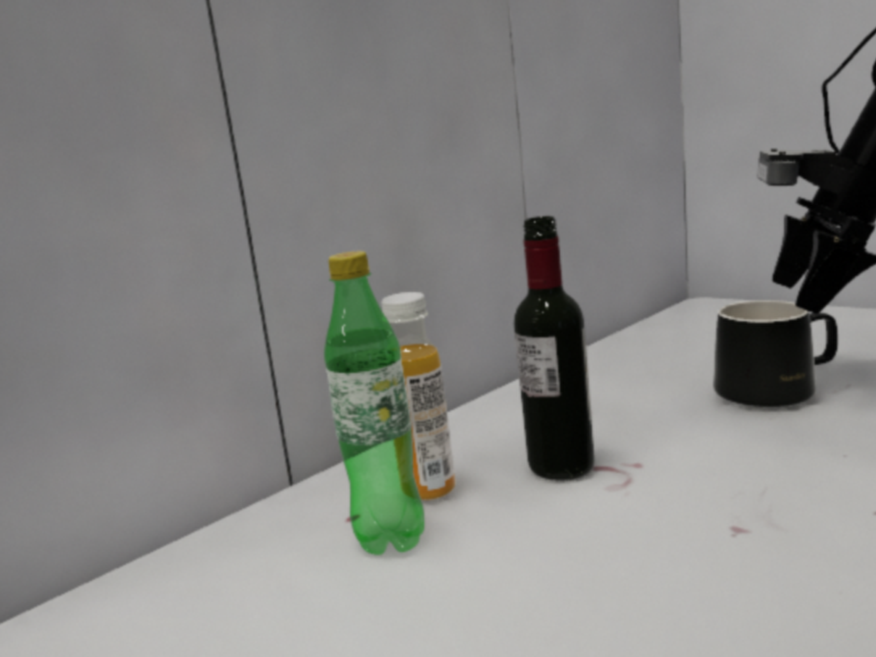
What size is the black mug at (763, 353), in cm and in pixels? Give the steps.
Real span ≈ 12.3 cm
Endpoints: (715, 353), (835, 353)
Span in pixels = 835 − 715 = 120 px
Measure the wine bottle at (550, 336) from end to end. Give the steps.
Real span ≈ 24.0 cm
Endpoints: (540, 216), (562, 481)
Span in pixels = √((562 − 540)² + (481 − 216)²) = 266 px
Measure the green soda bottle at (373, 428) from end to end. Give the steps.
Real span ≈ 21.6 cm
Endpoints: (350, 279), (392, 545)
Span in pixels = √((392 − 350)² + (545 − 279)²) = 269 px
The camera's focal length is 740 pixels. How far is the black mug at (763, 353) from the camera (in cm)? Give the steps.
Depth = focal length × real span ÷ span in pixels = 740 × 12.3 ÷ 120 = 75.8 cm
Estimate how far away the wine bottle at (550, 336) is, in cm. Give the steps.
Depth = focal length × real span ÷ span in pixels = 740 × 24.0 ÷ 266 = 66.8 cm
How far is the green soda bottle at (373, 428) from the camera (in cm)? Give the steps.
Depth = focal length × real span ÷ span in pixels = 740 × 21.6 ÷ 269 = 59.4 cm
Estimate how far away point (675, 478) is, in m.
0.66
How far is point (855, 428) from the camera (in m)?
0.69
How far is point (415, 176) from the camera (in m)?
0.83
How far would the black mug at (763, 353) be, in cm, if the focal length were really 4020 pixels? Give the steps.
Depth = focal length × real span ÷ span in pixels = 4020 × 12.3 ÷ 120 = 412.1 cm
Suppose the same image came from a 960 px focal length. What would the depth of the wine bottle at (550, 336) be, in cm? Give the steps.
Depth = focal length × real span ÷ span in pixels = 960 × 24.0 ÷ 266 = 86.6 cm
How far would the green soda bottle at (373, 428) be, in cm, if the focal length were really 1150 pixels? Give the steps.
Depth = focal length × real span ÷ span in pixels = 1150 × 21.6 ÷ 269 = 92.3 cm
